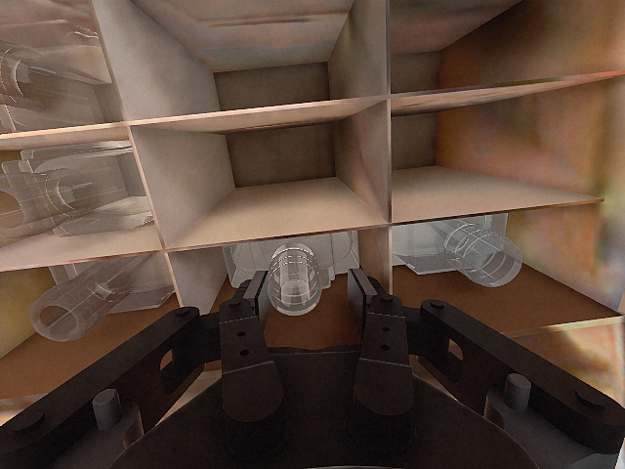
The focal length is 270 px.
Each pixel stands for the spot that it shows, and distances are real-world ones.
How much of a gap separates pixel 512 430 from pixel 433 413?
0.021 m

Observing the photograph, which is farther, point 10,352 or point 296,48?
point 296,48

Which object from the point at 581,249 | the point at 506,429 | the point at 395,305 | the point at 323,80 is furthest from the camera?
the point at 323,80

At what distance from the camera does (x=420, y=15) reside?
17.5 cm

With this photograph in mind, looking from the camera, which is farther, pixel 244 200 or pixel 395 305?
pixel 244 200

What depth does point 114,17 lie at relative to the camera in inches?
4.37

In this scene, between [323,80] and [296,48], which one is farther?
[323,80]

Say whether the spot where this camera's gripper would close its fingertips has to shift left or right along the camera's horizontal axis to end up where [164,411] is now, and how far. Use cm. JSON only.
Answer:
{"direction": "left", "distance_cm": 4.6}

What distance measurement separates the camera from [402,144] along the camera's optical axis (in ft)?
0.944

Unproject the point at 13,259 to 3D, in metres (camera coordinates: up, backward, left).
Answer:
(-0.012, -0.137, 0.149)

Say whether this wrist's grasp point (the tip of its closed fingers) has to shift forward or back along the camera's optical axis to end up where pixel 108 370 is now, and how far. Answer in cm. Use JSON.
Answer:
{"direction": "back", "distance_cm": 7.8}

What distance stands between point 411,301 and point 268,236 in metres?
0.094

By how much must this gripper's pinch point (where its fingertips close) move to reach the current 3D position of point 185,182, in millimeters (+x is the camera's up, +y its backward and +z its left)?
(61, -9, 73)

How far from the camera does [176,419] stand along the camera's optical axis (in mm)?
60

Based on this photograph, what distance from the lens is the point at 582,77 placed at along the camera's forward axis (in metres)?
0.118

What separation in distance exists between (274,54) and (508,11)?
0.164 metres

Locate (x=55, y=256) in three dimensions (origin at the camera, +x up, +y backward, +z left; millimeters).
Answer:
(-11, -135, 126)

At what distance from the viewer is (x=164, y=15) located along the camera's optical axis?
0.462 feet

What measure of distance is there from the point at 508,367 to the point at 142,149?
0.153 metres

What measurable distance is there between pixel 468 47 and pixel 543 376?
0.252 meters

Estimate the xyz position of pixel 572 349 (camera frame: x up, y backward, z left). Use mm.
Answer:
(-55, -132, -125)

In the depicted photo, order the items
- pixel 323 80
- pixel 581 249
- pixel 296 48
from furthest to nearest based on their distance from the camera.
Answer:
pixel 323 80
pixel 296 48
pixel 581 249

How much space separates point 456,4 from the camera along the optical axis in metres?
0.165

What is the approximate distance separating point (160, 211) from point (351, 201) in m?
0.110

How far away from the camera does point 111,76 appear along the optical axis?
0.106m

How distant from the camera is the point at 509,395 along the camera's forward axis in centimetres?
6.9

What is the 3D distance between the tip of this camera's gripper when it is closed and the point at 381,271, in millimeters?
42
